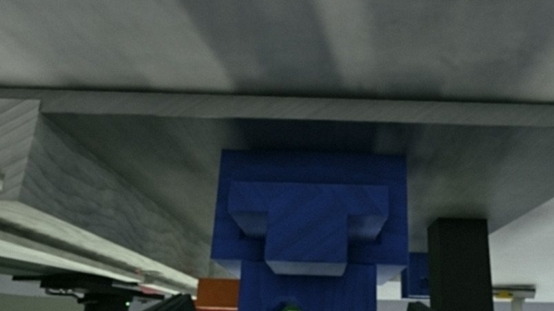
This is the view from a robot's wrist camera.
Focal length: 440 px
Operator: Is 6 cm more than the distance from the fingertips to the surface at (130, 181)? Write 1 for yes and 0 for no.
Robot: 0
